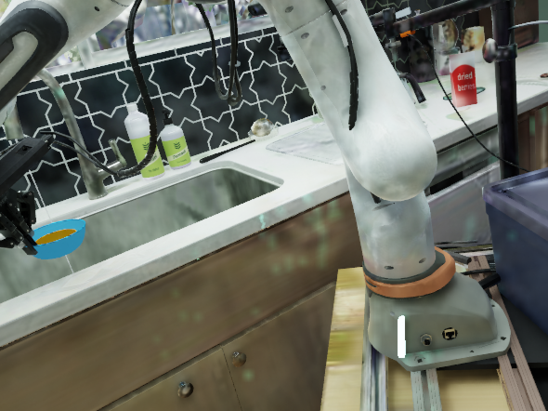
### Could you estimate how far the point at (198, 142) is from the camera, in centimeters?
154.8

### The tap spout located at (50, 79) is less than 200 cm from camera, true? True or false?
True

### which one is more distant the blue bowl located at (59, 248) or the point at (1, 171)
blue bowl located at (59, 248)

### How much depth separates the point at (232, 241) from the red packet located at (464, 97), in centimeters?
44.2

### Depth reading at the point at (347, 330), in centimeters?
89.3

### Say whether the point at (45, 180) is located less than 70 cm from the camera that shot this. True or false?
False

